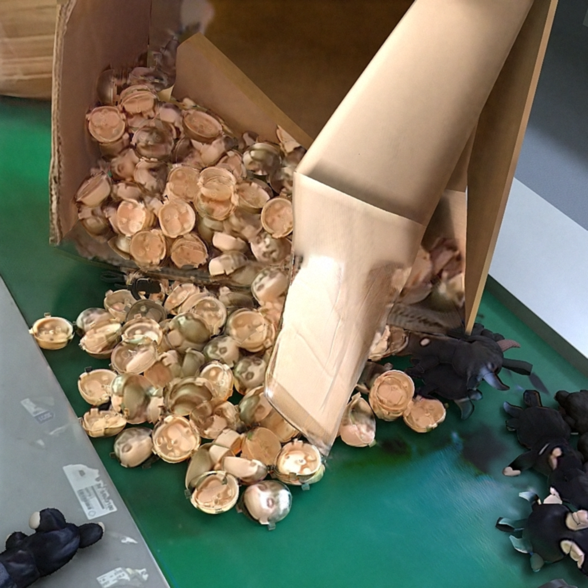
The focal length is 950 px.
**Question:** For the plush bull seen at column 545, row 537 and the surface at column 377, row 295, whose distance to the camera is larger? Reply in plain English.
**Answer:** Of the plush bull seen at column 545, row 537 and the surface at column 377, row 295, the one sitting further away is the surface at column 377, row 295.

**Question:** Say which is more distant from the camera: the surface at column 114, row 198 or the surface at column 453, row 181. Reply in plain English.
**Answer:** Between the surface at column 114, row 198 and the surface at column 453, row 181, the object deeper in the scene is the surface at column 453, row 181.

**Question:** Depth reading at the surface at column 399, row 217? No need to be exact. Reply in plain English.
**Answer:** The picture puts the surface at column 399, row 217 at a depth of 1.2 m.

**Question:** Distance from camera: which is greater, the surface at column 495, row 340 or the surface at column 269, row 89? Reply in plain English.
**Answer:** Between the surface at column 495, row 340 and the surface at column 269, row 89, the more distant from the lens is the surface at column 269, row 89.

